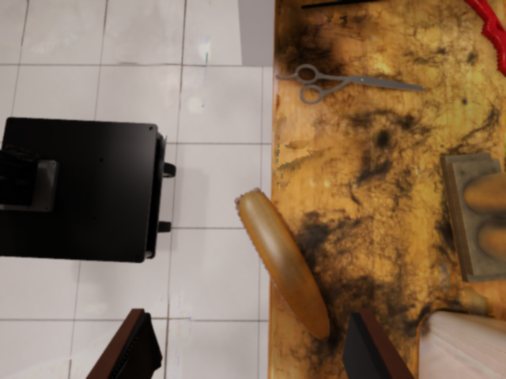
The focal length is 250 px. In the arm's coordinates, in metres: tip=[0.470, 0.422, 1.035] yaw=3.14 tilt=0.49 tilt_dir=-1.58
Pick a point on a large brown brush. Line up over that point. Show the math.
Large brown brush: at (295, 268)
Going straight down, the gripper lands at: (252, 230)
Offset right in the image: about 0.037 m
Offset up in the image: about 0.004 m
Image right, in the arm's axes = (cos(yaw), sin(yaw)) = (cos(3.14), sin(3.14)) = (-1.000, 0.002)
Image up, in the arm's axes = (-sin(yaw), cos(yaw)) = (-0.002, -1.000)
Move = offset right * image right + offset up * image up = 0.037 * (-1.000, 0.002) + 0.004 * (-0.002, -1.000) = (-0.037, -0.004) m
Goal = tip + move = (0.470, 0.422) + (-0.037, -0.004) = (0.433, 0.418) m
Distance to move = sqrt((-0.037)^2 + (-0.004)^2) = 0.037 m
Already lined up (within 0.02 m)? 0.037 >= 0.02, so no
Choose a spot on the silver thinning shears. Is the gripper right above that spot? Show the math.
Silver thinning shears: at (401, 86)
Going straight down, the gripper lands at: (252, 230)
Offset right in the image: about 0.165 m
Offset up in the image: about 0.191 m
Image right, in the arm's axes = (cos(yaw), sin(yaw)) = (cos(3.14), sin(3.14)) = (-1.000, 0.002)
Image up, in the arm's axes = (-sin(yaw), cos(yaw)) = (-0.002, -1.000)
Move = offset right * image right + offset up * image up = 0.165 * (-1.000, 0.002) + 0.191 * (-0.002, -1.000) = (-0.165, -0.191) m
Goal = tip + move = (0.470, 0.422) + (-0.165, -0.191) = (0.305, 0.231) m
Distance to move = sqrt((-0.165)^2 + (-0.191)^2) = 0.252 m
Lined up (within 0.02 m)? 0.252 >= 0.02, so no
